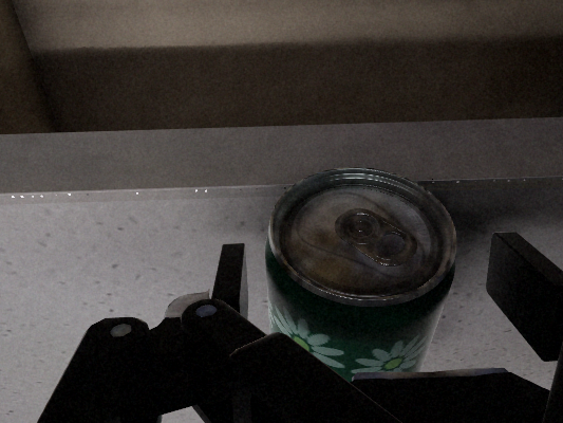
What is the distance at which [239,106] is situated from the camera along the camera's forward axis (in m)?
0.340

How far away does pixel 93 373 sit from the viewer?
0.309ft

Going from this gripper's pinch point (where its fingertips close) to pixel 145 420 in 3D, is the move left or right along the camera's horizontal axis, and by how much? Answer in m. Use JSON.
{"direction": "left", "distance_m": 0.057}

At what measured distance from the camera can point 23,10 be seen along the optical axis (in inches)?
11.30

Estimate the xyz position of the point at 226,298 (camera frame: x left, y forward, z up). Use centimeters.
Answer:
(1.4, 12.3, -2.2)

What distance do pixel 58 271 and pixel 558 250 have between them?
202 millimetres

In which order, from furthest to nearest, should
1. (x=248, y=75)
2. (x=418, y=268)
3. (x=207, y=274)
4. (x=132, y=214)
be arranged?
(x=248, y=75), (x=207, y=274), (x=132, y=214), (x=418, y=268)

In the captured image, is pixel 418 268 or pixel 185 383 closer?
pixel 185 383

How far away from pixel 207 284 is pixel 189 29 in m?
0.169

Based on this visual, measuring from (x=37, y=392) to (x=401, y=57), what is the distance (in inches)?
11.53

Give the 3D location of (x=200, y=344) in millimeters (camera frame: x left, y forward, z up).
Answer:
(17, 105, -28)

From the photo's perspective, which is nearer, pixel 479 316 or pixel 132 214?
pixel 132 214

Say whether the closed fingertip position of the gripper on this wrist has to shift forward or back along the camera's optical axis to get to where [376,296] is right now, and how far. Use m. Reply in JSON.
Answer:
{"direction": "back", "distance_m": 0.035}

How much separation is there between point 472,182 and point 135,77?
22.9cm

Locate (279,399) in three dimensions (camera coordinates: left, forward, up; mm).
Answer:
(0, 83, -31)

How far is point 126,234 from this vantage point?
0.614 ft

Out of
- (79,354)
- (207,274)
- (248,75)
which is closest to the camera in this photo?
(79,354)

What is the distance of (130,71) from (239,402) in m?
0.270

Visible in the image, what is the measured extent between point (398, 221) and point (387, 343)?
0.036m

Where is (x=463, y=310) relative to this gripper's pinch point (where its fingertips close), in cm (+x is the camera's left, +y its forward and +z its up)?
(-5.6, 6.3, -3.1)

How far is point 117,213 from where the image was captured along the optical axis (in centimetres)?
17.9

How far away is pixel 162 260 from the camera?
199 millimetres

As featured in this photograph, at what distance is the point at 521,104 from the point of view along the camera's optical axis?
1.154 ft

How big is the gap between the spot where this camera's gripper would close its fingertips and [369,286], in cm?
3.5

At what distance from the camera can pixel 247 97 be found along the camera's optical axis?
0.336 meters

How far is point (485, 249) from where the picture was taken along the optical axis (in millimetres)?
203

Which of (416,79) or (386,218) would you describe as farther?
(416,79)
